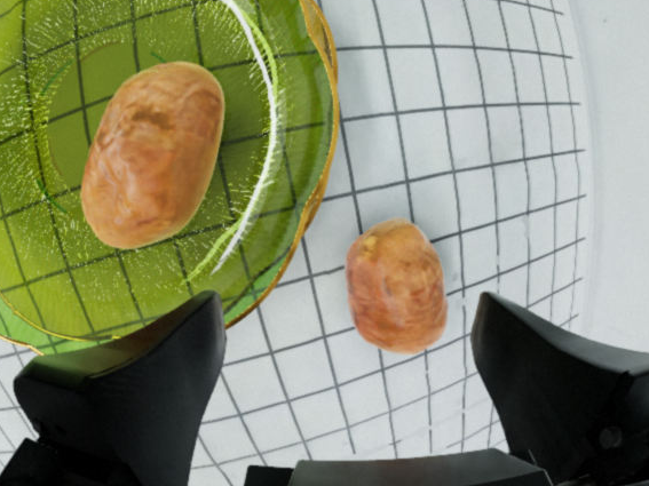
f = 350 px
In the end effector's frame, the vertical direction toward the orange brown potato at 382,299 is down.
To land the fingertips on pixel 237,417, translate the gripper 8.1cm left, 14.5cm down and 7.4cm forward.
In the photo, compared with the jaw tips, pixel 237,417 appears lower.
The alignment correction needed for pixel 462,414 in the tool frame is 12.3cm right and 21.1cm down.
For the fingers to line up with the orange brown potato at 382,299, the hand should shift 2.1cm right.
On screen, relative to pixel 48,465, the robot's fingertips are higher.
